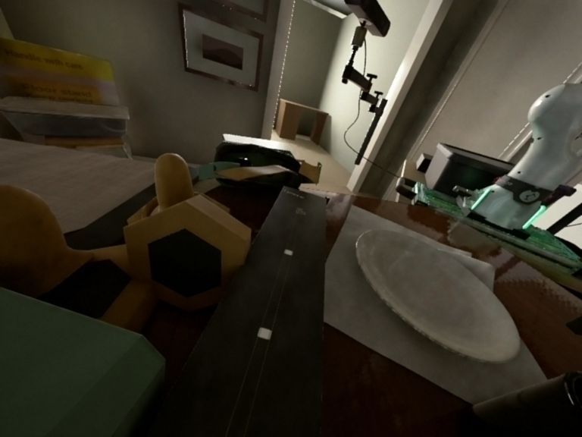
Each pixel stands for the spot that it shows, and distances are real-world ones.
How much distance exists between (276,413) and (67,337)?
10.9cm

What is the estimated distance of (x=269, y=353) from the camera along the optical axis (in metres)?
0.120

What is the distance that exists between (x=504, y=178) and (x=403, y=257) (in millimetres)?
609

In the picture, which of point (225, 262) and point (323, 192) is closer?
point (225, 262)

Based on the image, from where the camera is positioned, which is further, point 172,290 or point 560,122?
point 560,122

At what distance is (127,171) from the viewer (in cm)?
37.6

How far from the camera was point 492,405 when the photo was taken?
0.156m

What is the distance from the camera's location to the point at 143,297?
0.165 meters

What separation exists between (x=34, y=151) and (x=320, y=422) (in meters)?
0.610

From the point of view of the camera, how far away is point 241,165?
39.1 centimetres

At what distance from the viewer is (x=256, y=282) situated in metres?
0.161

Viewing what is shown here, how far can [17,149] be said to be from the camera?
34.5 centimetres

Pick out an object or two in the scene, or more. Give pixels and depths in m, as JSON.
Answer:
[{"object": "long black box", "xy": [239, 366], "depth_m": 0.111}, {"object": "white plate", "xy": [437, 300], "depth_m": 0.263}, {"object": "tan hexagonal block", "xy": [181, 259], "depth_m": 0.169}, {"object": "vr headset", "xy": [277, 171], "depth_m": 0.299}]

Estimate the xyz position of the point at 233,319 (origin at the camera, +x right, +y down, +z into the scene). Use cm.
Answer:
(-4.1, 7.2, 13.3)

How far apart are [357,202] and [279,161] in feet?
0.846

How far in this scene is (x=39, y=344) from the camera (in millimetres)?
83

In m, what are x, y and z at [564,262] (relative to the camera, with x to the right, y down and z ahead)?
(0.828, 0.132, 0.561)

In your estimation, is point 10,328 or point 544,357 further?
point 544,357
